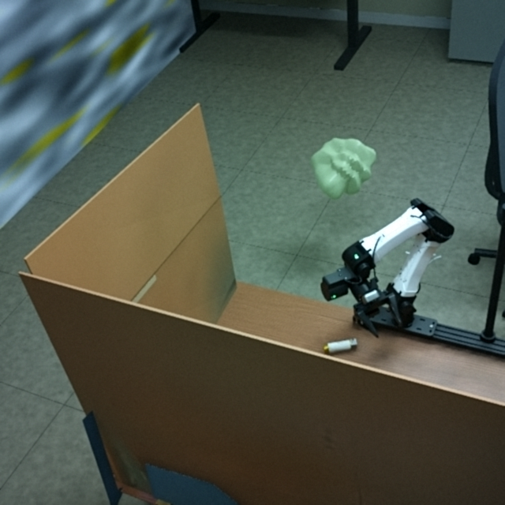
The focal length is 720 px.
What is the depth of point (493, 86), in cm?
261.3
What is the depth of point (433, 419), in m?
1.189
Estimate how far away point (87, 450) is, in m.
2.918
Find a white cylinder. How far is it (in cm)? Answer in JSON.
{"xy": [340, 345], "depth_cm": 218.8}
